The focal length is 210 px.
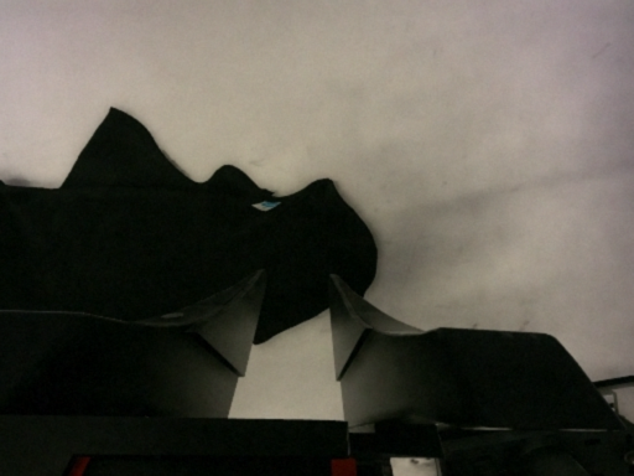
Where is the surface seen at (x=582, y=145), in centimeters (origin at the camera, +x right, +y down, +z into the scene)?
(26.6, -9.2, 21.1)

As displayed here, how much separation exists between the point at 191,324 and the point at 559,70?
1.178 ft

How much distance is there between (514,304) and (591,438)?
0.149m

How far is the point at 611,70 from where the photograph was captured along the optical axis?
0.666 ft

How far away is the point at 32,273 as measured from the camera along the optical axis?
22.1 centimetres

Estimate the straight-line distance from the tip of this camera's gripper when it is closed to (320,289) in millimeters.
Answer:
99

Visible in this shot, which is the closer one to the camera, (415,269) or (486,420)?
(486,420)

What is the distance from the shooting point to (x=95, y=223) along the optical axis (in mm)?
220

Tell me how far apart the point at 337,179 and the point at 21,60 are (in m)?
0.351

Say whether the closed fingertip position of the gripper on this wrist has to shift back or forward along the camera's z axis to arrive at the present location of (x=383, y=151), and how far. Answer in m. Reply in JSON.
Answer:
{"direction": "forward", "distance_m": 0.077}

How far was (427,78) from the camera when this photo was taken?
20.9 centimetres

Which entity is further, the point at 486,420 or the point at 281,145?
the point at 281,145

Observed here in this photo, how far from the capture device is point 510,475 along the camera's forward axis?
0.700 feet

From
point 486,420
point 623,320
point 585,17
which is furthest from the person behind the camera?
point 623,320

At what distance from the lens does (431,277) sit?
0.230m

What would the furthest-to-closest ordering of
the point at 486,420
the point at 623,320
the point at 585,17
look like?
the point at 623,320 > the point at 585,17 > the point at 486,420

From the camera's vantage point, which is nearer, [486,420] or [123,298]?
[486,420]

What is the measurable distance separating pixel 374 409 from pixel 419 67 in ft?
0.905

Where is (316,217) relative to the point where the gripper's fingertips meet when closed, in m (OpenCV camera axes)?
(0.013, -0.042, 0.075)

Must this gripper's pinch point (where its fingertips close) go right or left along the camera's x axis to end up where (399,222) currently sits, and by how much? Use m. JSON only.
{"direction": "right", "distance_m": 0.101}

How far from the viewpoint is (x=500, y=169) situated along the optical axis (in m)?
0.216

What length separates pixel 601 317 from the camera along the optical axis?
0.229 meters

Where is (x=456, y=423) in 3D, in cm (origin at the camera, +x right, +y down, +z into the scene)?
(2.0, 2.6, 3.0)

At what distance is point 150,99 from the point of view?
220 mm

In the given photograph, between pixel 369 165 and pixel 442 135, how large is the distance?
3.08 inches

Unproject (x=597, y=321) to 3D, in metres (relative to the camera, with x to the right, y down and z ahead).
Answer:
(0.305, 0.091, 0.230)

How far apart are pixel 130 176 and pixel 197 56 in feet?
0.462
